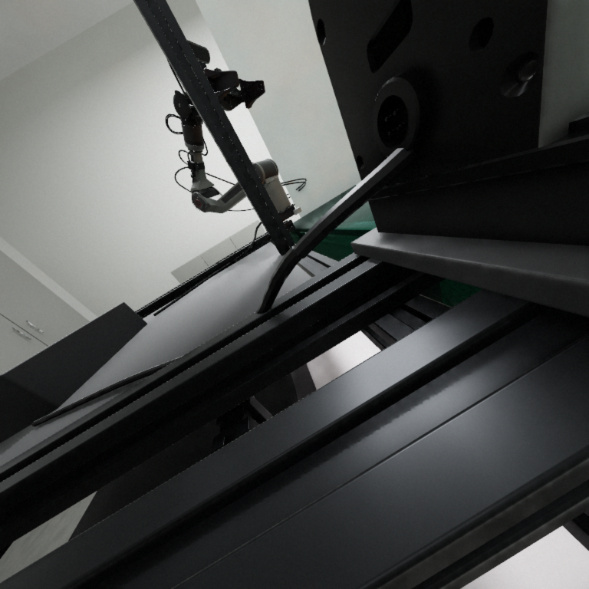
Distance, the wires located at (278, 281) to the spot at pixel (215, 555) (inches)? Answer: ~3 inches
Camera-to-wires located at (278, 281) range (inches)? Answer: ~3 inches
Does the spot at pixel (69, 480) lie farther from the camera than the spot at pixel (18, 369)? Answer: no
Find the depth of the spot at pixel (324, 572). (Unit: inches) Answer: ~1 inch
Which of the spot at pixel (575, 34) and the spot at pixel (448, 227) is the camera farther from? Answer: the spot at pixel (448, 227)
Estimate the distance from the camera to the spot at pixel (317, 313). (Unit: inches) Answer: ~4 inches
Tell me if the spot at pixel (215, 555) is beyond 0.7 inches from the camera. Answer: yes
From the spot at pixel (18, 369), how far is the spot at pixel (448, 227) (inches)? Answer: ~17 inches
